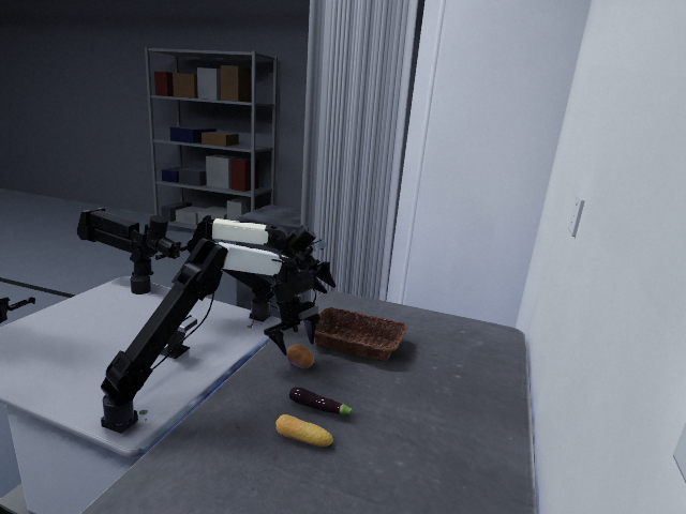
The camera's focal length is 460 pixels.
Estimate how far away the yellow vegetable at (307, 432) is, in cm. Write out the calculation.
Physical span ≈ 13.6 cm
Endpoints: (275, 421), (333, 441)
Apparent span = √((333 − 275)² + (441 − 421)²) = 61 px
Distance = focal length × physical span ÷ apparent span = 460 × 13.6 ÷ 61 = 102.6 cm
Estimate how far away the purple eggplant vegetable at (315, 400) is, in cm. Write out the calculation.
Physical span ≈ 16.3 cm
Endpoints: (289, 392), (351, 412)
Apparent span = √((351 − 289)² + (412 − 392)²) = 65 px
Distance = focal length × physical span ÷ apparent span = 460 × 16.3 ÷ 65 = 115.4 cm
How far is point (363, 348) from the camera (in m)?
1.357
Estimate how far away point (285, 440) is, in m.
1.016
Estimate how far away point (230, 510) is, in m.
0.834
